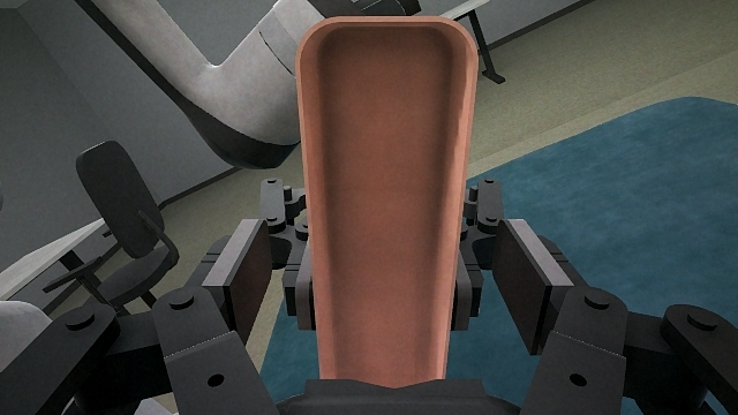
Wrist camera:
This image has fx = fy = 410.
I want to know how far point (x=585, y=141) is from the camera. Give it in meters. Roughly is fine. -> around 0.65 m
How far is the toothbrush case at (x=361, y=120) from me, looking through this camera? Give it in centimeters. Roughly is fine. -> around 13 cm
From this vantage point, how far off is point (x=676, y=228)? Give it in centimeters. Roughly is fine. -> around 42 cm
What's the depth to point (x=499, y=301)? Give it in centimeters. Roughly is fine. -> around 44 cm
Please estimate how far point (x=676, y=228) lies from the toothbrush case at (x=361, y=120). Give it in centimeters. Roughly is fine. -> around 43 cm
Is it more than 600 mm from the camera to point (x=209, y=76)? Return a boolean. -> false
